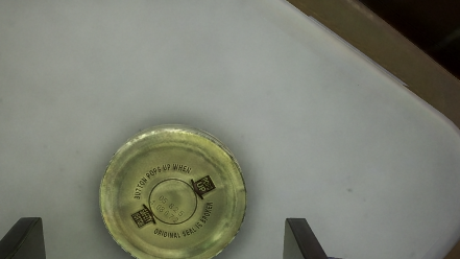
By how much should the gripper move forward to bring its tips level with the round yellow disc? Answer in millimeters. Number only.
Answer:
32
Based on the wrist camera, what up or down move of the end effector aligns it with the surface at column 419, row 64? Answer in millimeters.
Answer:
up 55
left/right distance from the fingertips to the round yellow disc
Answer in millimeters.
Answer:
right 10
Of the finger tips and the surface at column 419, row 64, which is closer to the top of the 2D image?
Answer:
the surface at column 419, row 64
